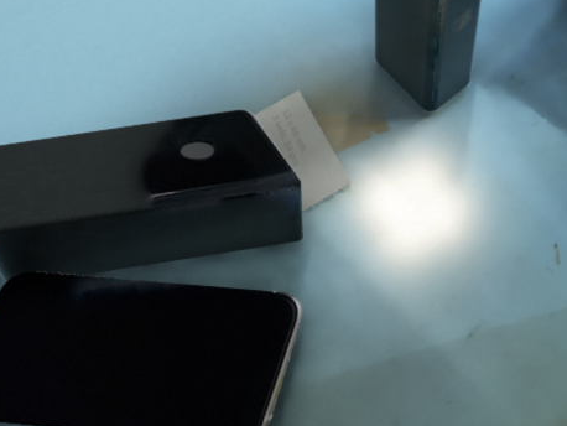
> How far is the black phone seen at (206,390) away from the dark tall box seen at (440,27)?
204 millimeters.
> Depth to the black box seen at (105,247), please.
556 millimeters.
> Using depth, how far is the black box seen at (105,247) from pixel (379,65)?
185 millimeters.
> Could you tell me how far apart pixel (395,377) and pixel (424,39) really are?
164 millimeters.
> For this image, determine the depth of the black phone seen at (206,390).
529 millimeters.
